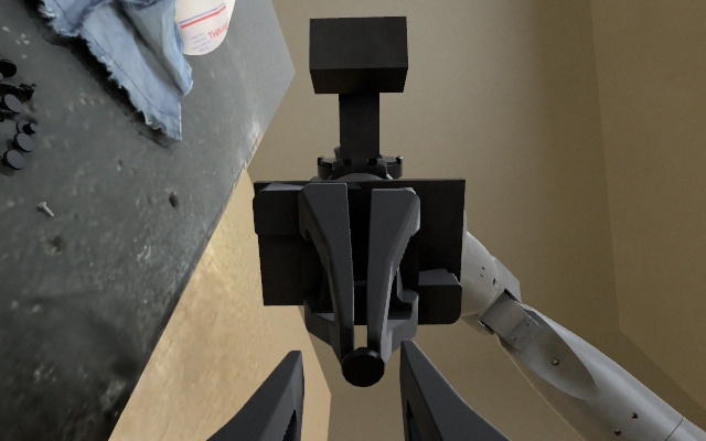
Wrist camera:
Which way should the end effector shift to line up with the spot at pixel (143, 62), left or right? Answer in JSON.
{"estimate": "left"}
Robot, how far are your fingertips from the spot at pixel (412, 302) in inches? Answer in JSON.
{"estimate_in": 2.5}
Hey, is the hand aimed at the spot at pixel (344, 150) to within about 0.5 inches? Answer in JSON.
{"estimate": false}
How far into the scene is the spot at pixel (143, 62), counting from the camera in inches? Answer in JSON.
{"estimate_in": 14.3}
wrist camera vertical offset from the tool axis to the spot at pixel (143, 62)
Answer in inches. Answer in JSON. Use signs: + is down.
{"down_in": -2.3}
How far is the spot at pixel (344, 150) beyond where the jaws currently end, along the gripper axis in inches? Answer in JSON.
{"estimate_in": 4.6}
